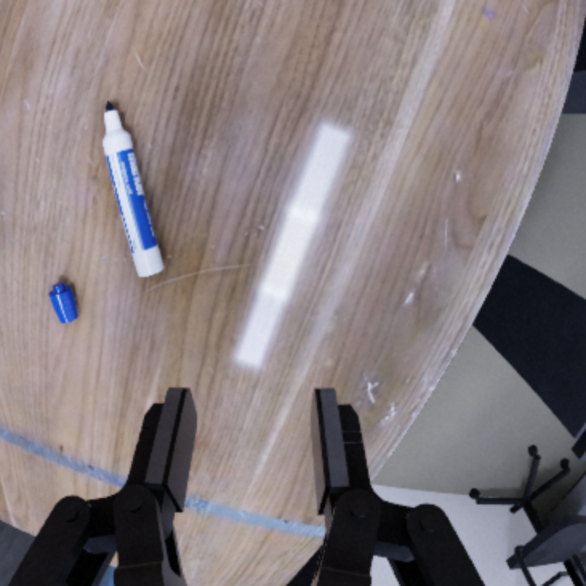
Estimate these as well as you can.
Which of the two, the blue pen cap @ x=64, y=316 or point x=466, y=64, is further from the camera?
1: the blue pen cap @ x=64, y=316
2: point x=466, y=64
1
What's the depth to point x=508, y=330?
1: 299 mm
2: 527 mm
2
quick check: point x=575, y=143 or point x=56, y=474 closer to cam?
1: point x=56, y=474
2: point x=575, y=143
1
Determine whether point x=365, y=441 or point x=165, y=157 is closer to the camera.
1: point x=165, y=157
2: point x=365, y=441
1
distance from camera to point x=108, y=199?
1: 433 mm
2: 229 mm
2
